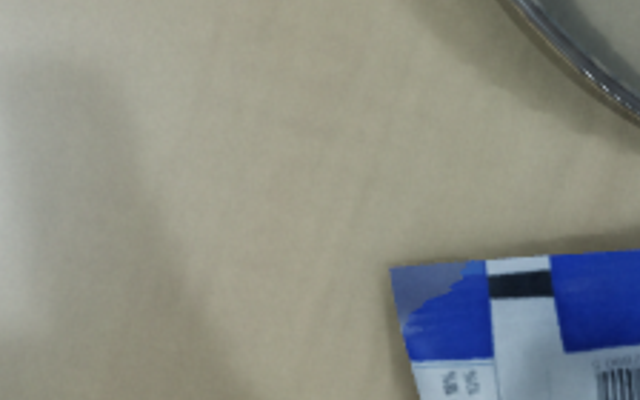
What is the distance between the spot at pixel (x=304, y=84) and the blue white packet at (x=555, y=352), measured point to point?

Best guess: 7.6 cm.

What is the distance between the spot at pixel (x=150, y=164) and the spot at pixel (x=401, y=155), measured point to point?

Best guess: 5.3 cm.

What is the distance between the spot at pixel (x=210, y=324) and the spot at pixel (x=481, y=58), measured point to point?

Best guess: 8.1 cm.

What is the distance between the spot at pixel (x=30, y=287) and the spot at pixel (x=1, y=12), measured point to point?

Best guess: 5.9 cm.

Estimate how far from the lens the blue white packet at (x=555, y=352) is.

The camera is 20.4 cm from the blue white packet at (x=555, y=352).

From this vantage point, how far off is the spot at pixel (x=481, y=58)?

That's 21.8 cm.

